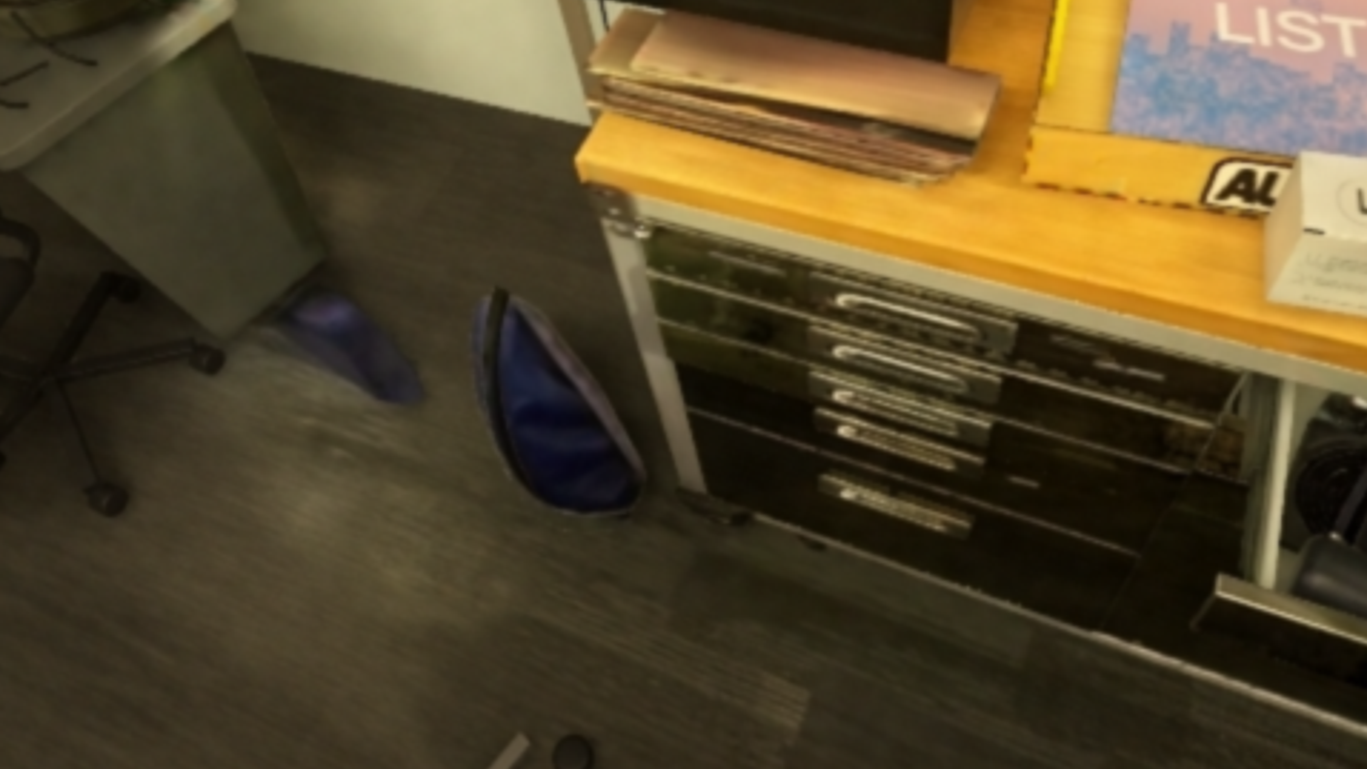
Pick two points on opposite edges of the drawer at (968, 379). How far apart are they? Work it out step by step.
True size ≈ 57.4 cm
Endpoints: (652, 293), (1206, 444)
Apparent size = √((1206 − 652)² + (444 − 293)²) = 574 px
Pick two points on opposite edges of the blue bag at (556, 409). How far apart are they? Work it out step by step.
True size ≈ 21.0 cm
Endpoints: (492, 445), (600, 386)
Apparent size = √((600 − 492)² + (445 − 386)²) = 123 px
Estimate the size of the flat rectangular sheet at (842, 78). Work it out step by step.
True size ≈ 34.0 cm
Endpoints: (649, 36), (989, 111)
Apparent size = √((989 − 649)² + (111 − 36)²) = 348 px
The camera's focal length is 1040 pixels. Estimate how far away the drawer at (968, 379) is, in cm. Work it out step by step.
Distance = focal length × true size / apparent size = 1040 × 57.4 / 574 = 104.0 cm
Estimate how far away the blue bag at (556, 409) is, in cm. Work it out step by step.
Distance = focal length × true size / apparent size = 1040 × 21.0 / 123 = 177.6 cm
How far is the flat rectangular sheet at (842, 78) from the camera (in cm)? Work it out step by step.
Distance = focal length × true size / apparent size = 1040 × 34.0 / 348 = 101.6 cm
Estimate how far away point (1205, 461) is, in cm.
100.1
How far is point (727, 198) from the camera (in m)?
1.00
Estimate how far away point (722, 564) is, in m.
1.76
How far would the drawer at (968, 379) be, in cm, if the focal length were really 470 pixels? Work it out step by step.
Distance = focal length × true size / apparent size = 470 × 57.4 / 574 = 47.0 cm
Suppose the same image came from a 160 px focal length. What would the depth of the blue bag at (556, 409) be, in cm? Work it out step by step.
Distance = focal length × true size / apparent size = 160 × 21.0 / 123 = 27.3 cm
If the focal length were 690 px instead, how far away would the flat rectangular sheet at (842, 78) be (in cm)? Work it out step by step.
Distance = focal length × true size / apparent size = 690 × 34.0 / 348 = 67.4 cm
